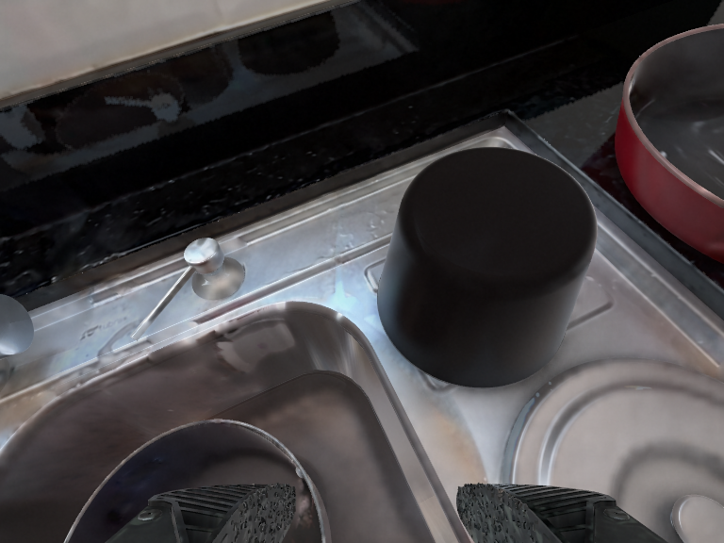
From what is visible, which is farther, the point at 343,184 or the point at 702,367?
the point at 343,184

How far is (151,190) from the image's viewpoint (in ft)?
1.16

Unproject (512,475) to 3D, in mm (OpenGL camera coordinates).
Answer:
(89, -120, -221)

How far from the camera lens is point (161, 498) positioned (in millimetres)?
98

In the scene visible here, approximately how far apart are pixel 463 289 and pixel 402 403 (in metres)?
0.11

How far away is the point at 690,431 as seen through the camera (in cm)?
21.8

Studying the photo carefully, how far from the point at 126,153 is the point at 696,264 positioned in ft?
1.48

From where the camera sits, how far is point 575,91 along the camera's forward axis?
37.7cm

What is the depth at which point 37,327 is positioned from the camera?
30.9cm

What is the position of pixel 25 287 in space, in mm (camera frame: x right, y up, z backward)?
(-273, -13, -304)

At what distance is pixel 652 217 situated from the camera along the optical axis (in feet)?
0.92

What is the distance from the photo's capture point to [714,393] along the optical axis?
0.23 m

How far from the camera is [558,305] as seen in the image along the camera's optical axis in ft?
0.65

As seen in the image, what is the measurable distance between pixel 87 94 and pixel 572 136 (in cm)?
40.2

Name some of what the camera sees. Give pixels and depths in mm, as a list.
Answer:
- silver sink fixture (209, 254): 286 mm
- black cylinder (485, 323): 201 mm

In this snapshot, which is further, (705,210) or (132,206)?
(132,206)

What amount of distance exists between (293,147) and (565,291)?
0.918 feet

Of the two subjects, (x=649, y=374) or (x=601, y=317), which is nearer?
(x=649, y=374)
